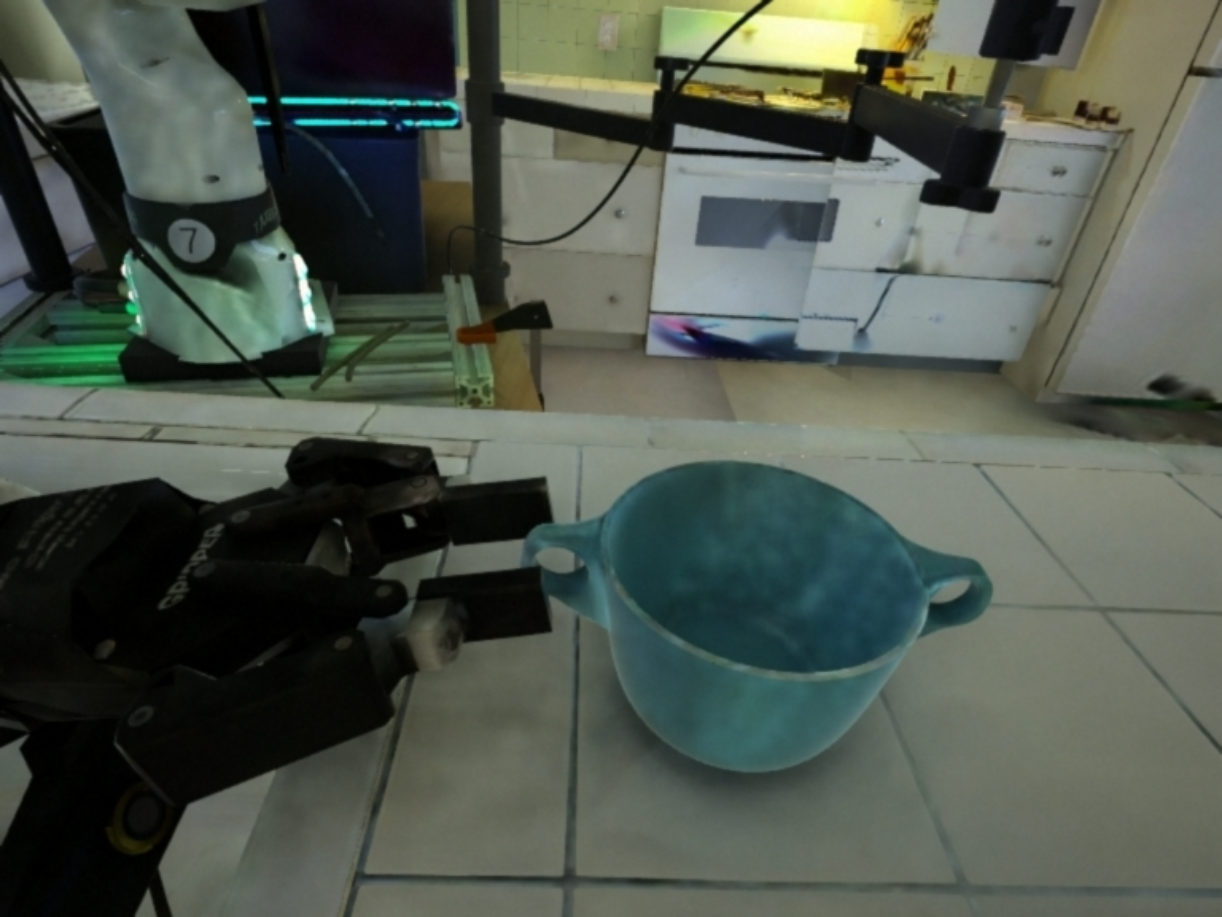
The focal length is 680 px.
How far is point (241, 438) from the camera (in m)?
0.36
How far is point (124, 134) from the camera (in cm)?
54.4
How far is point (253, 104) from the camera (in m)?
0.82
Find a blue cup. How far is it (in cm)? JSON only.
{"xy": [726, 671], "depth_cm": 17.1}
